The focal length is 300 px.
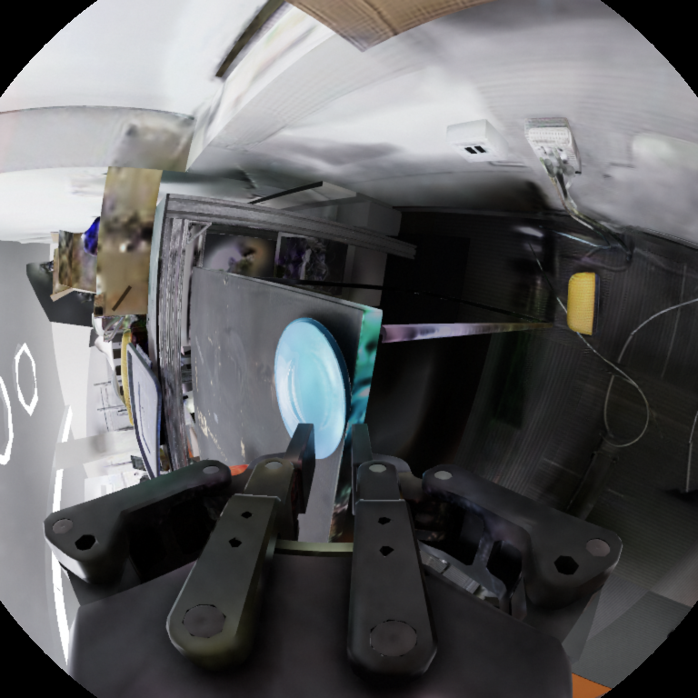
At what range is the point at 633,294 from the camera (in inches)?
19.50

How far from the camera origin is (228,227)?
3.867ft

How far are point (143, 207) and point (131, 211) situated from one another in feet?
0.116

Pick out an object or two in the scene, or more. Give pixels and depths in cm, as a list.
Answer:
- yellow block (579,297): 56.8 cm
- blue plate (301,397): 22.2 cm

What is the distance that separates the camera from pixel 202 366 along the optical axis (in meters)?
0.504

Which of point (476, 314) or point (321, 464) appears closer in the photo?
point (321, 464)

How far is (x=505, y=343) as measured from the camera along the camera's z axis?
79.8cm

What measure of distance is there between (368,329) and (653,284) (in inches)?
31.84

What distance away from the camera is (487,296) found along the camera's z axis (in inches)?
32.63

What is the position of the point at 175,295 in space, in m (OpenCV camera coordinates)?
(-0.368, -0.113, 0.549)

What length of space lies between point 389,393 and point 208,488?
0.175m

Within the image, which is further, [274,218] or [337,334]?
[274,218]

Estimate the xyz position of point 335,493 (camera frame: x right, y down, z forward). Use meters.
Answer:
(-0.011, 0.118, 0.221)

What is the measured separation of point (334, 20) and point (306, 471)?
0.976 feet

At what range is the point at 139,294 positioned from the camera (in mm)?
682

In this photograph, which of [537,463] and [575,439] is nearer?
[575,439]

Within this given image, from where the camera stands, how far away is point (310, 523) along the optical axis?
259mm

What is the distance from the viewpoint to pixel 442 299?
0.947 metres
